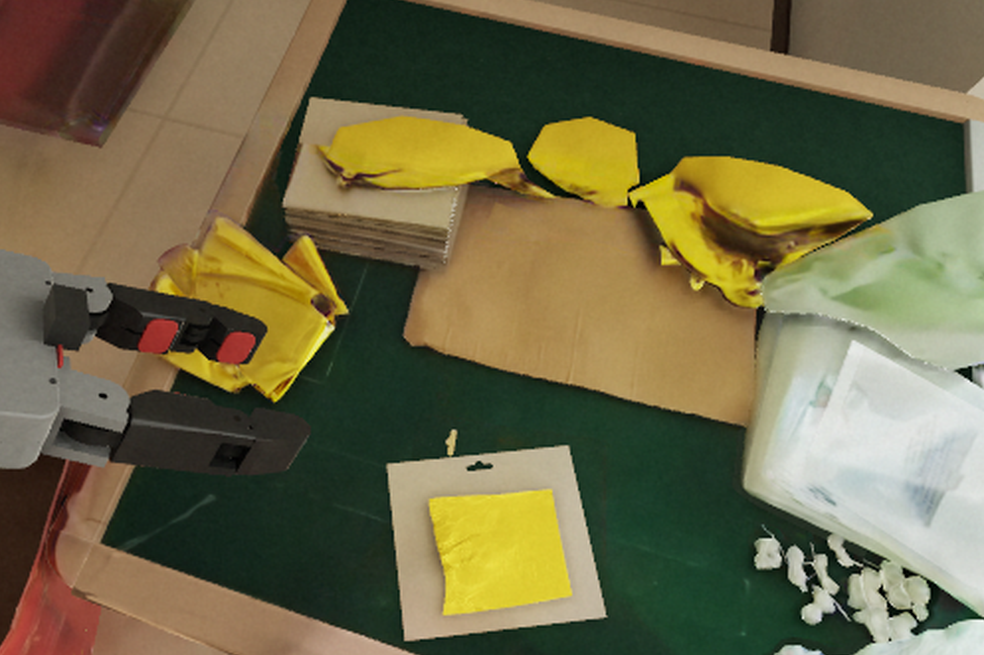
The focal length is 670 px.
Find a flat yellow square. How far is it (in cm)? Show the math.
Location: (525, 562)
Edge pixels: (441, 556), (560, 540)
Span in the image = sqrt((560 - 441)^2 + (556 - 540)^2) = 120 px
True span: about 12.0 cm
Depth = focal length * true span / span in the image = 670 * 12.0 / 120 = 67.0 cm
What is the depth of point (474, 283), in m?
0.80
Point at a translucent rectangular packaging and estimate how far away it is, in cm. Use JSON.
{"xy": [921, 499], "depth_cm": 65.2}
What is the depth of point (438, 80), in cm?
94.0
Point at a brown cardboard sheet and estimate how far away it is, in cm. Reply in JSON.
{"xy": [587, 285], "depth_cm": 79.5}
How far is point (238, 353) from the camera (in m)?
0.61
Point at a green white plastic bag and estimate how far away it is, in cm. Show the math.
Location: (967, 252)
Edge pixels: (950, 198), (963, 367)
Span in the image = sqrt((963 - 950)^2 + (367 - 198)^2) = 169 px
True span: about 18.8 cm
Depth = focal length * true span / span in the image = 670 * 18.8 / 169 = 74.5 cm
